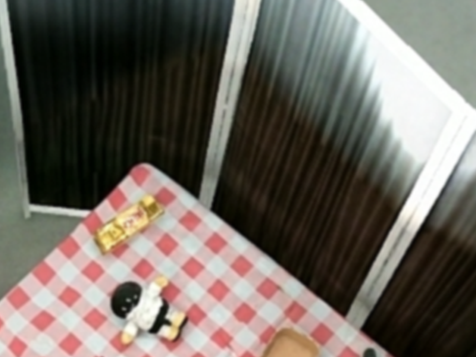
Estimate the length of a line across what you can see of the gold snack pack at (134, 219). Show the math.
Actual span ≈ 17.1 cm
Edge pixels: (97, 245), (158, 203)
Span in pixels = √((158 − 97)² + (245 − 203)²) = 74 px
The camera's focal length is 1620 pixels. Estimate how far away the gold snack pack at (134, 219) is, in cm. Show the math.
Depth = focal length × actual span / span in pixels = 1620 × 17.1 / 74 = 374.4 cm
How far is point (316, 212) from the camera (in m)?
3.68
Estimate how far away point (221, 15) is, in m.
3.23
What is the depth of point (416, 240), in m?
3.38
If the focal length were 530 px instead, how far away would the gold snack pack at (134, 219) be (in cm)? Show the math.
Depth = focal length × actual span / span in pixels = 530 × 17.1 / 74 = 122.5 cm
